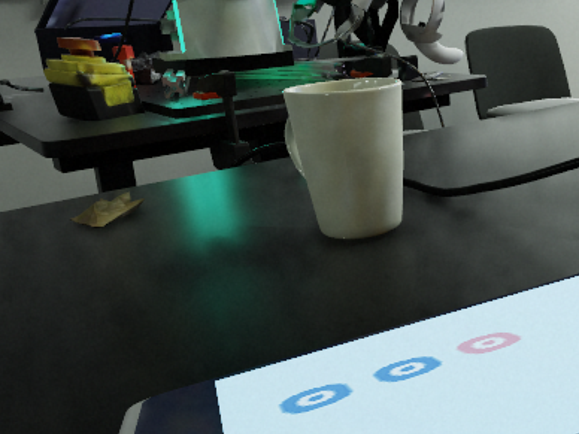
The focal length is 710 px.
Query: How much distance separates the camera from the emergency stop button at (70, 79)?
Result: 104.0 centimetres
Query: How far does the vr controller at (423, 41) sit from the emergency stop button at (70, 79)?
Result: 49.2 centimetres
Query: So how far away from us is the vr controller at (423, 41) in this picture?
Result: 115.5 centimetres
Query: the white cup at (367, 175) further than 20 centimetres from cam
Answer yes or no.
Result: yes
